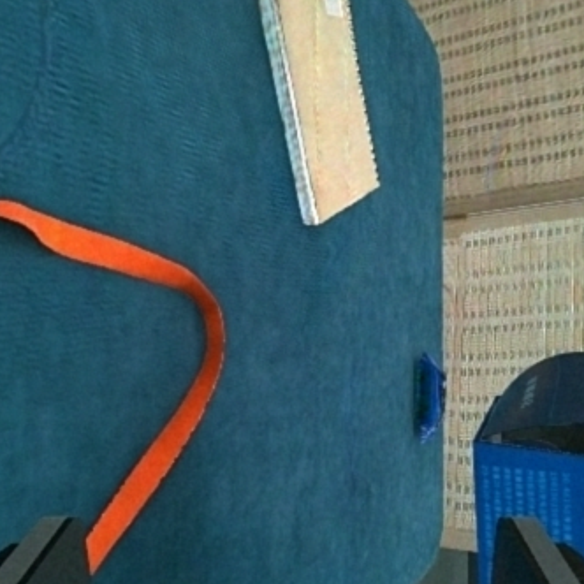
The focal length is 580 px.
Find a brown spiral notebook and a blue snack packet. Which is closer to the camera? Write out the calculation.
Brown spiral notebook: at (343, 175), depth: about 50.5 cm
Blue snack packet: at (424, 414), depth: about 69.8 cm
Depths: 50.5 < 69.8
Answer: brown spiral notebook
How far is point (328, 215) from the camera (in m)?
0.477
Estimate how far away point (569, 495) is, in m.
0.214
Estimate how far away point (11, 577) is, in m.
0.098
